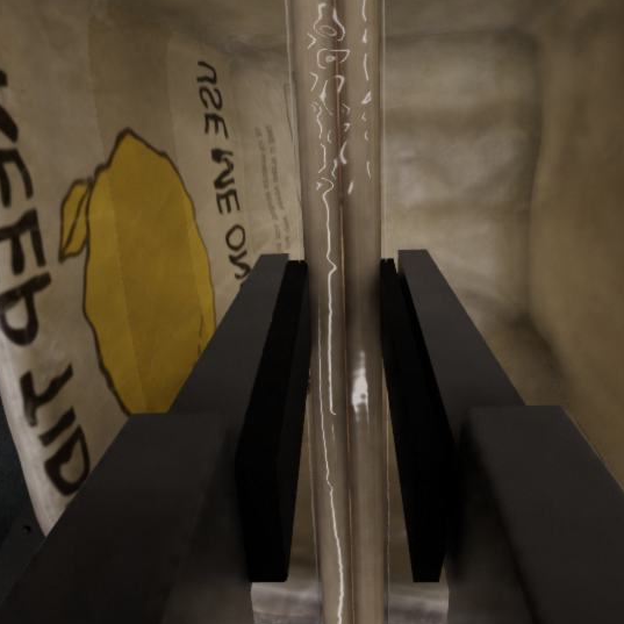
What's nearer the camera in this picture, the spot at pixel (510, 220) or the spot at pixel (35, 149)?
The spot at pixel (35, 149).

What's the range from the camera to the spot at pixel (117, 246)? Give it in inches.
6.2 inches.

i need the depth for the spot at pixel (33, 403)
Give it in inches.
5.1 inches.

